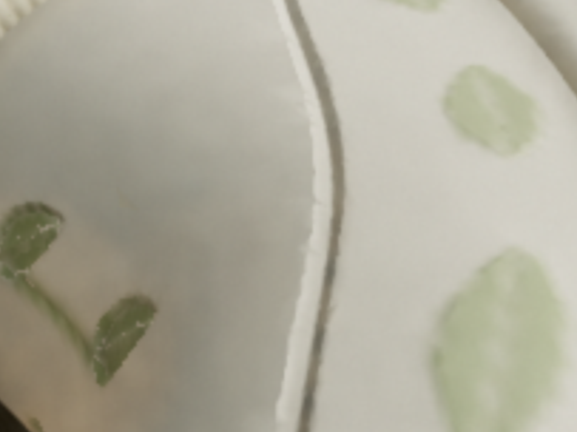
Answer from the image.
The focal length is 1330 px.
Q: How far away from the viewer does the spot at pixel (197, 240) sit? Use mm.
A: 107 mm
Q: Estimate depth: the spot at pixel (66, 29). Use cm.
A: 15 cm
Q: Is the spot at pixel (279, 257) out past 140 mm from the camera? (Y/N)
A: N
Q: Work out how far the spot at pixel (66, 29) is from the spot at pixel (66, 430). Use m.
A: 0.04 m
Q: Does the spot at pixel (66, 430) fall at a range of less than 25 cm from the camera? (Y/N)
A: Y
